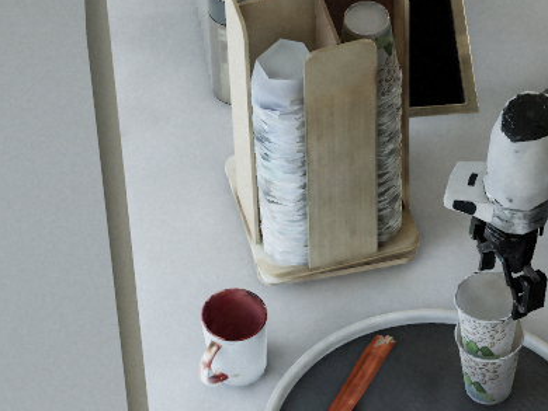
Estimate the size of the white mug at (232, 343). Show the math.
Real span ≈ 13.2 cm
Edge pixels: (232, 287), (232, 385)
Span in pixels = 385 - 287 = 98 px
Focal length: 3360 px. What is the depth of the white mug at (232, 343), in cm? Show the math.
Distance = focal length × real span / span in pixels = 3360 × 13.2 / 98 = 452.6 cm
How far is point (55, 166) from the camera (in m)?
2.70
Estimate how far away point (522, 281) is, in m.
4.16
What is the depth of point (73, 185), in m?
2.72
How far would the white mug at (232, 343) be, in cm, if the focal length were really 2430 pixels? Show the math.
Distance = focal length × real span / span in pixels = 2430 × 13.2 / 98 = 327.3 cm
